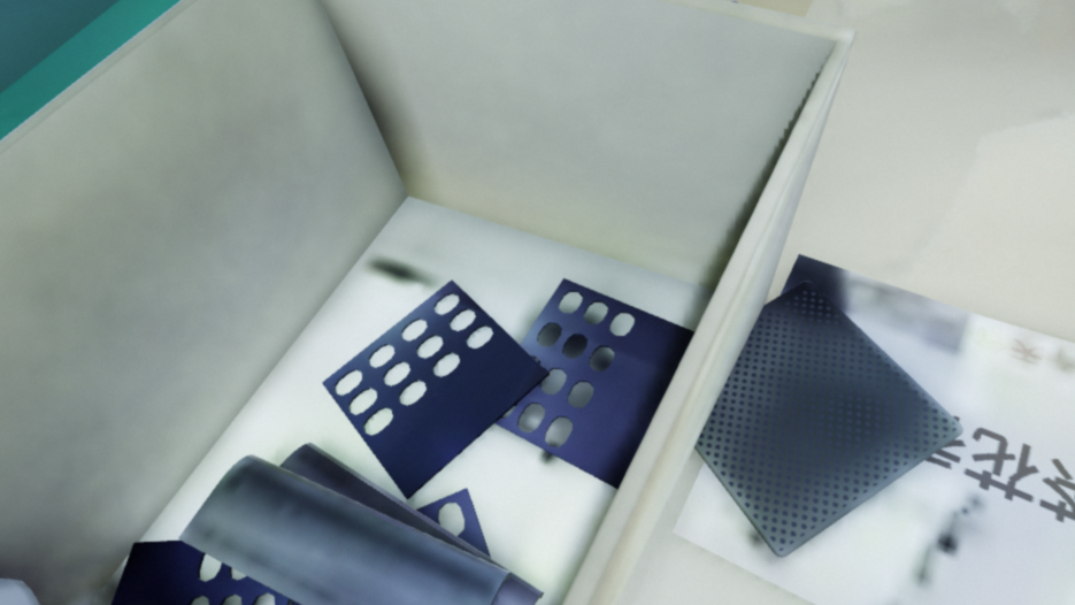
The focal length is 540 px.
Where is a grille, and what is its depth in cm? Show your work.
Pixel: (837, 389)
Opposite edges: (717, 479), (885, 353)
Span in pixels = sqrt((885 - 717)**2 + (479 - 353)**2) = 210 px
Actual span ~ 5.5 cm
Distance = focal length * actual span / span in pixels = 540 * 5.5 / 210 = 14.1 cm
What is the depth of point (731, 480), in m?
0.13
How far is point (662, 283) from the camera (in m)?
0.15
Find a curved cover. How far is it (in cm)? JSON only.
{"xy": [442, 591], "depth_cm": 10.9}
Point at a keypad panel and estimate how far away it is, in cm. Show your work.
Pixel: (636, 359)
Opposite edges: (551, 454), (624, 303)
Span in pixels = sqrt((624 - 551)**2 + (454 - 303)**2) = 168 px
Actual span ~ 4.6 cm
Distance = focal length * actual span / span in pixels = 540 * 4.6 / 168 = 14.8 cm
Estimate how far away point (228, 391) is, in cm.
14.6
